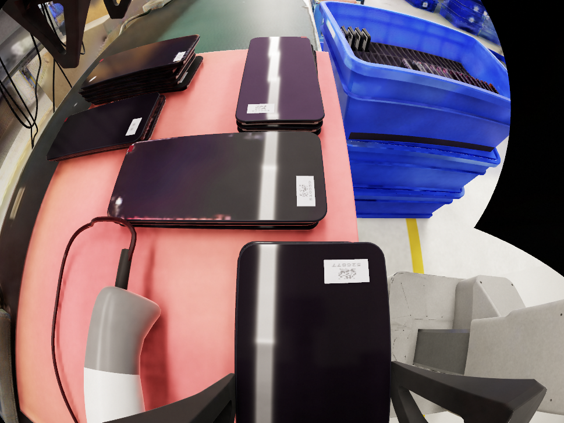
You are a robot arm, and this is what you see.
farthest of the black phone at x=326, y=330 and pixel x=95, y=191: Pixel x=95, y=191
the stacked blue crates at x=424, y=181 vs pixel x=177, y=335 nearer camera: Pixel x=177, y=335
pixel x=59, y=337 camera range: 132 millimeters
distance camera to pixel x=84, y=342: 134 millimeters
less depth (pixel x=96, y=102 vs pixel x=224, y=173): Pixel x=224, y=173
